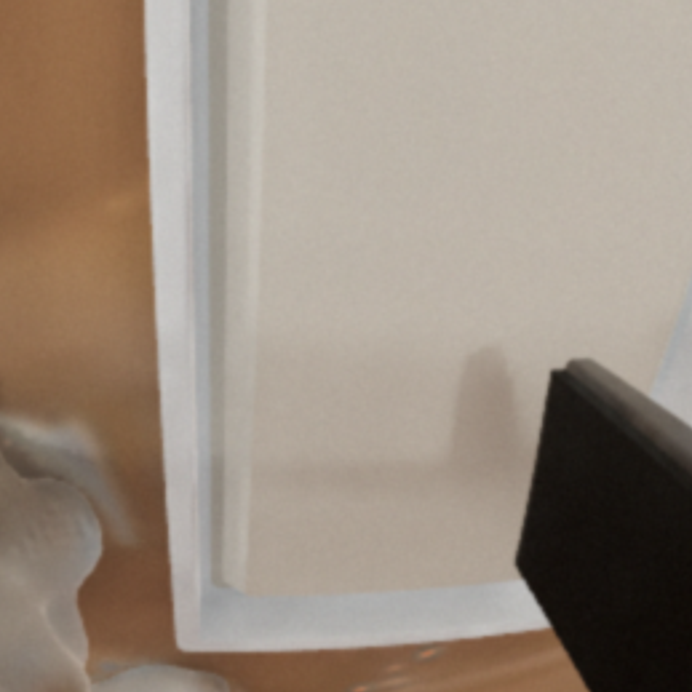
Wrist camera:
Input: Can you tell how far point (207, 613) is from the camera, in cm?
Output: About 16.5 cm.
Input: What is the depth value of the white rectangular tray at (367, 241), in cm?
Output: About 11.2 cm.
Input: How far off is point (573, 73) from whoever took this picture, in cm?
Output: About 10.1 cm.
